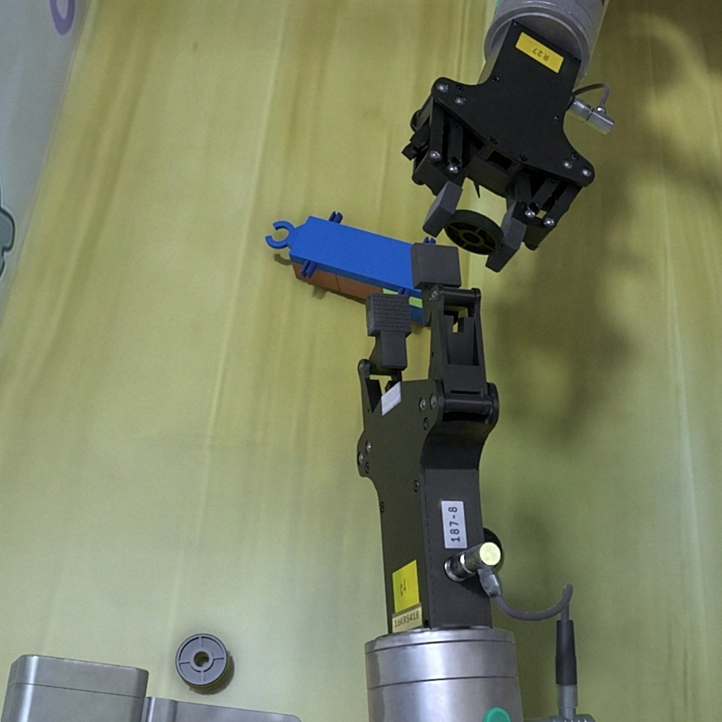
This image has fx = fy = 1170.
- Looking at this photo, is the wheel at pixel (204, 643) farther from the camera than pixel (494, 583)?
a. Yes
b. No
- a
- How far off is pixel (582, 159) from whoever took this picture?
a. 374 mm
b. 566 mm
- b
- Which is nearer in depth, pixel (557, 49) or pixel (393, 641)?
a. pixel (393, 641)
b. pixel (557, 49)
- a
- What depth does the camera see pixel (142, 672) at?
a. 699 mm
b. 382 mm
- b
